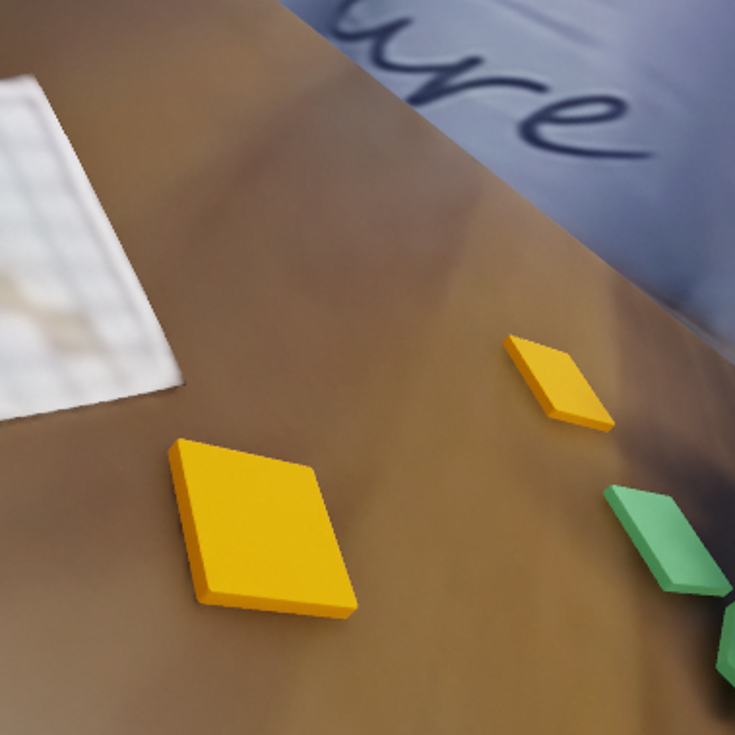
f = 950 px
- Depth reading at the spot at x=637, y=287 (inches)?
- Approximately 14.9 inches
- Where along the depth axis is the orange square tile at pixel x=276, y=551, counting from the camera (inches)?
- Approximately 5.5 inches
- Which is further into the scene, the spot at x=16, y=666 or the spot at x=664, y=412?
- The spot at x=664, y=412
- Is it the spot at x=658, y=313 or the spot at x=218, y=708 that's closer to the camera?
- The spot at x=218, y=708
